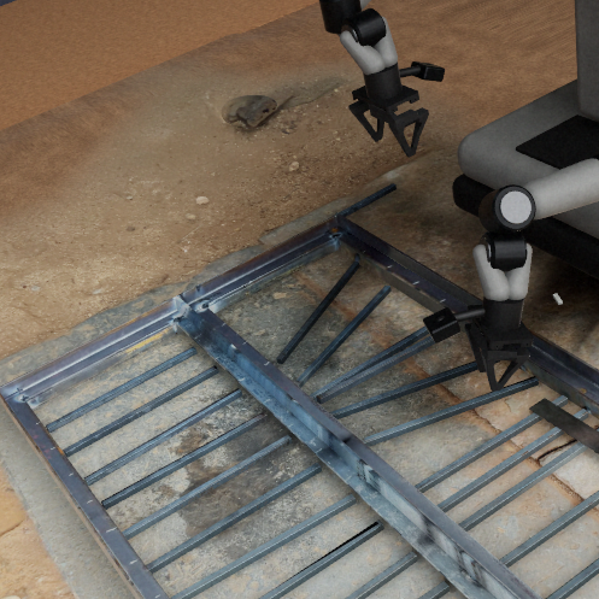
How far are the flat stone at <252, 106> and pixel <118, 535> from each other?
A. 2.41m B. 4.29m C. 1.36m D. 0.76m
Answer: C. 1.36m
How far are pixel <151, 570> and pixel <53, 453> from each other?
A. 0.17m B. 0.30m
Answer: B. 0.30m
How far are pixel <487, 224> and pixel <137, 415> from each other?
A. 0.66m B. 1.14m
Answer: A. 0.66m
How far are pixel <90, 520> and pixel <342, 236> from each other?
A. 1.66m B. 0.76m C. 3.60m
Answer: B. 0.76m
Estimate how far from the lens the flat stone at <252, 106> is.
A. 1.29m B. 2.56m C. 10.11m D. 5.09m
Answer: B. 2.56m
